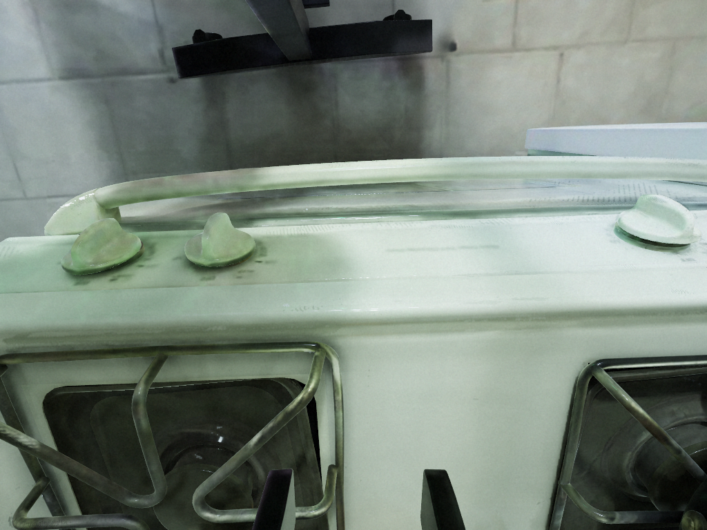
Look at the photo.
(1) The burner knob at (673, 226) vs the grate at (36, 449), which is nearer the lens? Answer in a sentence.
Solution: In this photo, of the burner knob at (673, 226) and the grate at (36, 449), the one closer to the camera is the grate.
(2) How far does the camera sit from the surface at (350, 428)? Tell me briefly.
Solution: The surface at (350, 428) is at a depth of 27.3cm.
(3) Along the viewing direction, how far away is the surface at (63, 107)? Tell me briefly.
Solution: The camera is separated from the surface at (63, 107) by 102.0cm.
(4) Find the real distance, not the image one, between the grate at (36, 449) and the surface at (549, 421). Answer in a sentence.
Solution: A straight line from the grate at (36, 449) to the surface at (549, 421) would be 33.3cm long.
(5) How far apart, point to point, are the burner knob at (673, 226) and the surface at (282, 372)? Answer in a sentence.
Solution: The distance separating the burner knob at (673, 226) and the surface at (282, 372) is roughly 29.9cm.
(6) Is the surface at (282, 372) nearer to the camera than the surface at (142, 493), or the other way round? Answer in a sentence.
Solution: Looking at the surface at (142, 493) and the surface at (282, 372), the camera sits closer to the surface at (282, 372).
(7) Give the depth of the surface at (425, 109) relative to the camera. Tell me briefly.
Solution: The surface at (425, 109) appears at a camera distance of 104.3cm.
